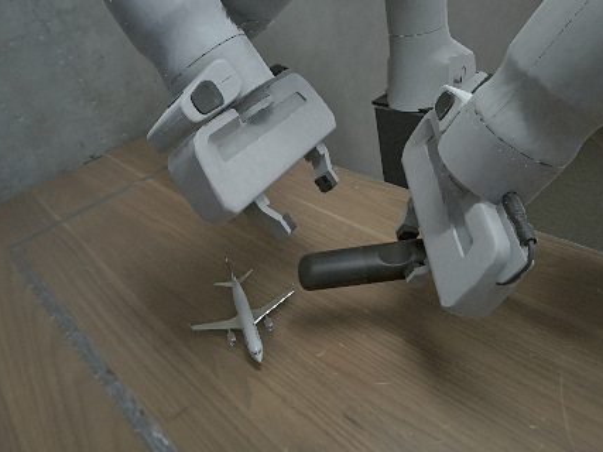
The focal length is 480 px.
ok so the toy airplane at 240,302 and point 108,165, which one is further away from the camera in this shot
Answer in a sentence.
My answer is point 108,165.
In terms of distance from the camera, by what margin does point 434,84 exceed point 585,19 (millimeters)? Tell me briefly.
Just about 632 millimetres.
depth of point 20,185
(Unit: millimeters) Tell me briefly.
Depth: 1023 millimetres.
Range to point 348,414 (millimeters)? Tell me briefly.
Maybe 432 millimetres.
Estimate how far from the lens point 496,366 is. (Unit: millimeters) Answer in a sentence.
The depth is 441 millimetres.
how far away is point 365,140 from the camera in this shot
(Unit: millimeters) Tell me briefly.
Close to 1630 millimetres.
What's the 3D distance point 348,414 to point 365,140 (millimeters)? Answer in a sentence.
I get 1293 millimetres.
how far away is the toy airplane at 240,302 from point 496,366
(Unit: millimeters) Tell me briefly.
Close to 273 millimetres.
